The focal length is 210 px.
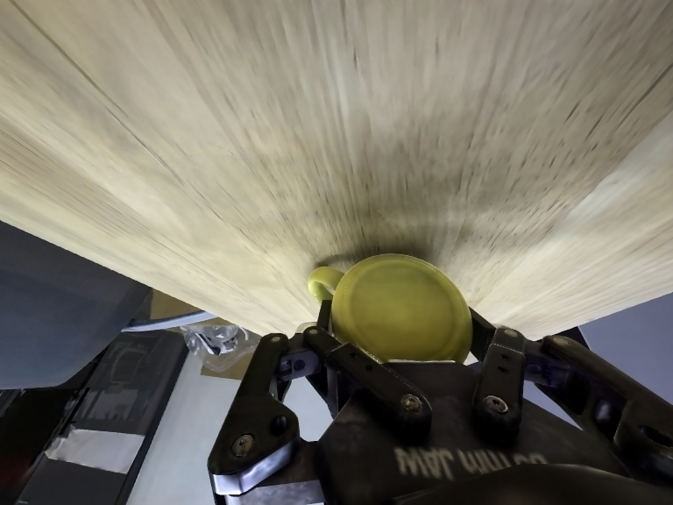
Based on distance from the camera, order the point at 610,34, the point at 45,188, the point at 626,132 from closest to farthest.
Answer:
the point at 610,34 < the point at 626,132 < the point at 45,188

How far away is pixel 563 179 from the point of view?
0.096 m

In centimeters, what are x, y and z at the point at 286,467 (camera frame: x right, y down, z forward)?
(-1.4, 6.2, 6.0)

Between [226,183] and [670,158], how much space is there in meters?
0.196

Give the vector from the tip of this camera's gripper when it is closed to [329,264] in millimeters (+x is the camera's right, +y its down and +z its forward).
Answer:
(-46, -31, 11)

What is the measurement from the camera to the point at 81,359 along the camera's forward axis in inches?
20.03

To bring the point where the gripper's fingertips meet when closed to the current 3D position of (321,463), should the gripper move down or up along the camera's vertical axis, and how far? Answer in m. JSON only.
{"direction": "down", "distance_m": 0.018}

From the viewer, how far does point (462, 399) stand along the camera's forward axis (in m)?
0.072

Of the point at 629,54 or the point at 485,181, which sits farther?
the point at 485,181

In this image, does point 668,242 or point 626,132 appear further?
point 668,242

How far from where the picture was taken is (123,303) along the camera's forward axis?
1.865ft

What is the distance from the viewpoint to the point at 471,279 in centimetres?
18.2

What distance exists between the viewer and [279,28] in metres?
0.062

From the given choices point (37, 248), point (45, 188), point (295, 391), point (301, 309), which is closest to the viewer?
point (45, 188)

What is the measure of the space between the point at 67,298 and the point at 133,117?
695 mm

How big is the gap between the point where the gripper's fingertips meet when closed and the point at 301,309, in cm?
15.6

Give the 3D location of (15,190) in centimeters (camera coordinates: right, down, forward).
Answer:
(-19.5, -3.8, 12.8)

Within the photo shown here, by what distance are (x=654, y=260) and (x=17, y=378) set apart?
97.9 cm

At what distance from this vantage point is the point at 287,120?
0.083 m

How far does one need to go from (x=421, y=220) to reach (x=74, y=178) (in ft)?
0.644

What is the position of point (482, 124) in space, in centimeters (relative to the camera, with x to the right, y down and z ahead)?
(5.5, -4.8, 8.0)

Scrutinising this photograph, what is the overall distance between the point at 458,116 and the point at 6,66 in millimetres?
162

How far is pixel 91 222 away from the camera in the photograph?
0.150m

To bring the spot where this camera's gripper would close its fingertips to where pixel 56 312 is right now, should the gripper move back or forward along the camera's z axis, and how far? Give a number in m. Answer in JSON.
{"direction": "forward", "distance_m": 0.308}

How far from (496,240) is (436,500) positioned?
5.63 inches

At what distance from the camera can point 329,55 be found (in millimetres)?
66

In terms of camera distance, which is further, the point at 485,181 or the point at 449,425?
the point at 485,181
